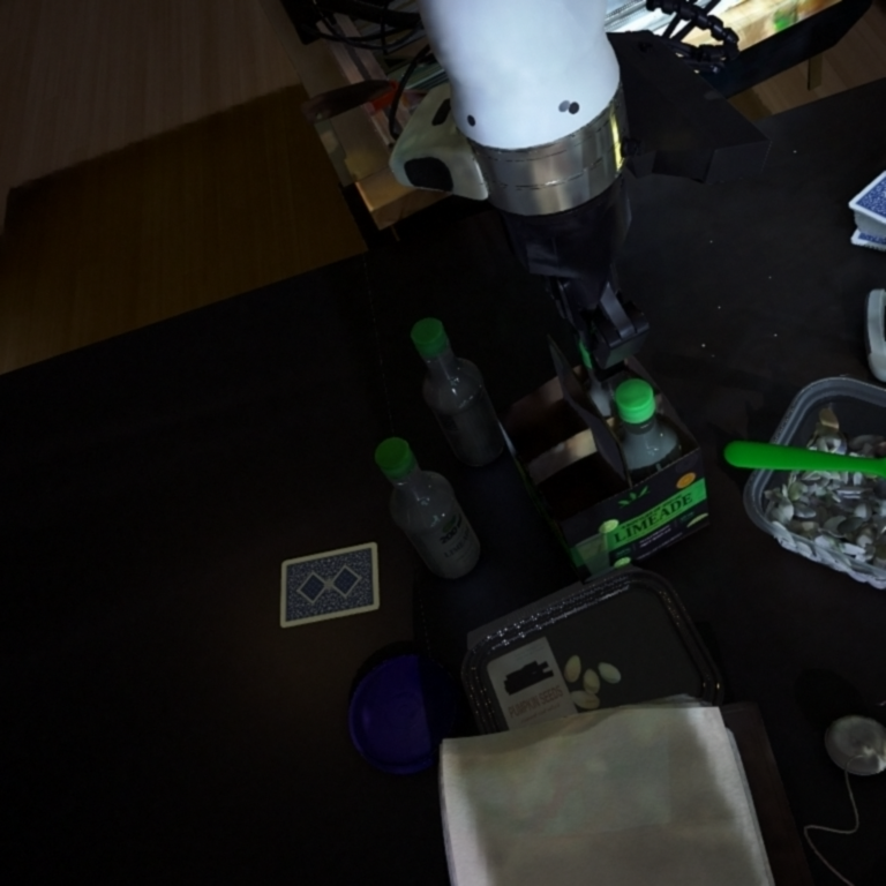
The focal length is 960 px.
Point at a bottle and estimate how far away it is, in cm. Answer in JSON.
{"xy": [456, 392], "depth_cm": 75.8}
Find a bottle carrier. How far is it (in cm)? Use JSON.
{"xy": [565, 482], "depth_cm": 80.7}
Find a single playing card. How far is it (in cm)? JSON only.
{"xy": [320, 575], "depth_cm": 82.6}
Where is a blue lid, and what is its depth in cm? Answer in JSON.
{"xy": [406, 718], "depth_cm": 73.0}
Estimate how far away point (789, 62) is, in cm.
105.3
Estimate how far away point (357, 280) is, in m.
1.012
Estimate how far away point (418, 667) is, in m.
0.750
